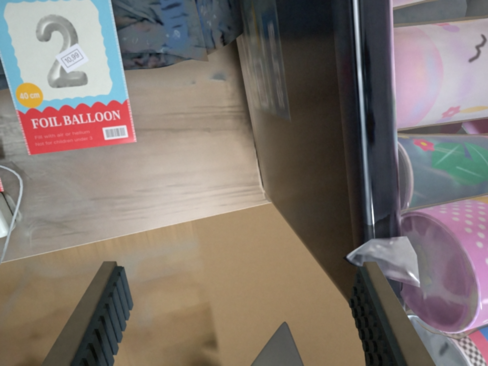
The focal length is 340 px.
- fingers to the surface at (122,91) forward along the approach axis: 31.5 cm
- fingers to the surface at (388,208) forward along the approach axis: 6.8 cm
- fingers to the surface at (350,168) forward along the approach axis: 8.0 cm
- L/R of the surface at (388,208) w.r.t. gripper: right
- L/R offset from the gripper to the surface at (350,168): 6.4 cm to the right
- gripper lateral delta to the surface at (122,91): 14.5 cm to the left
